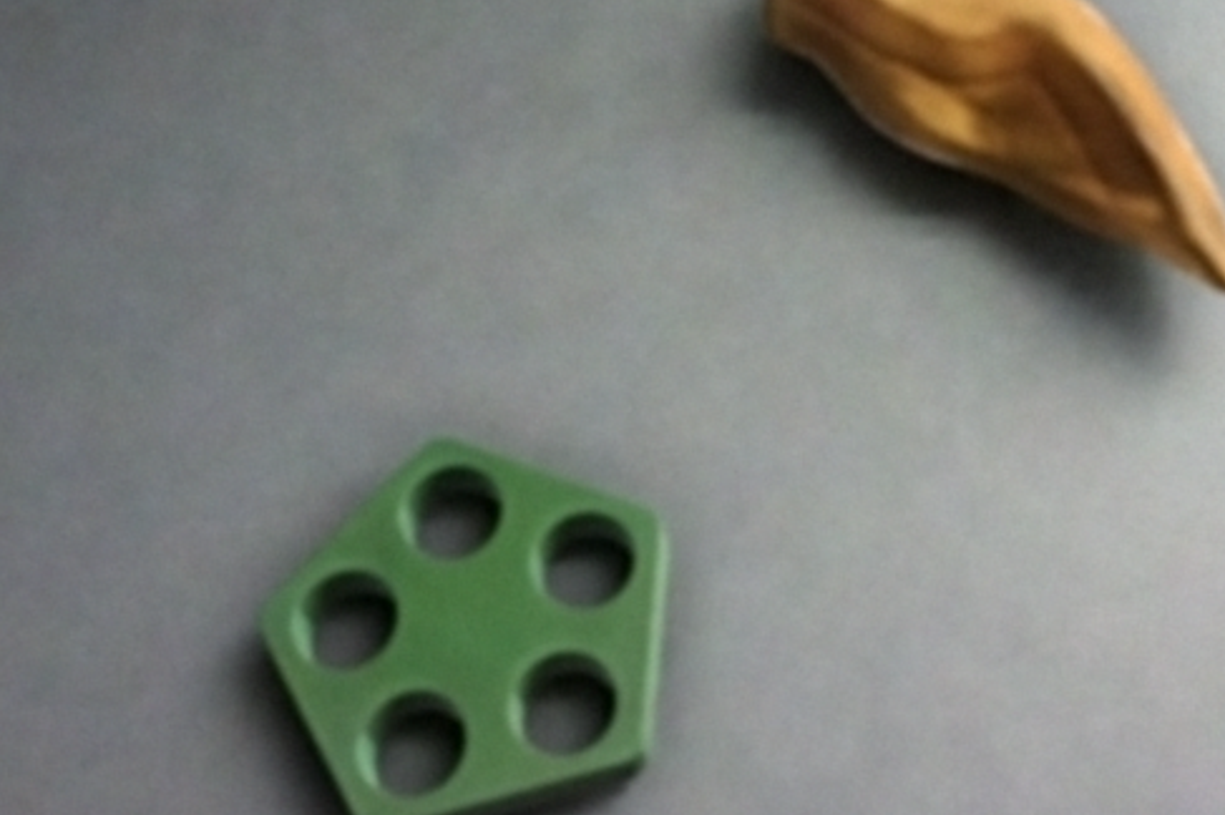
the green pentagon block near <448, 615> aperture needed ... 49 mm
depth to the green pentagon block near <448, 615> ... 241 mm
